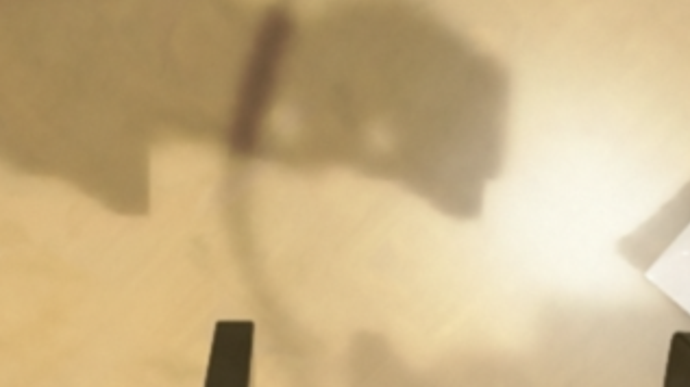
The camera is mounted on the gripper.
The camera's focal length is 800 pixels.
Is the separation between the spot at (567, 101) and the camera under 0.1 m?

no

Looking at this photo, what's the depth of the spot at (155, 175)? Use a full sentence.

Relative to the camera, the spot at (155, 175) sits at a depth of 0.210 m.

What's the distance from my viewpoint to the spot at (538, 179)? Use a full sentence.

Measured from the camera, the spot at (538, 179) is 0.219 m away.

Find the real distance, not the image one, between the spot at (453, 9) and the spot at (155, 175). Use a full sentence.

The distance from the spot at (453, 9) to the spot at (155, 175) is 0.089 m.

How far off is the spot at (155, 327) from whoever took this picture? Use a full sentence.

In camera coordinates, the spot at (155, 327) has a depth of 0.222 m.

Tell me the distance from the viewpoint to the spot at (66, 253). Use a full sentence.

The photo places the spot at (66, 253) at a depth of 0.214 m.

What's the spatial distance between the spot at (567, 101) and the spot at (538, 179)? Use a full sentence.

The spot at (567, 101) and the spot at (538, 179) sit about 0.022 m from each other.

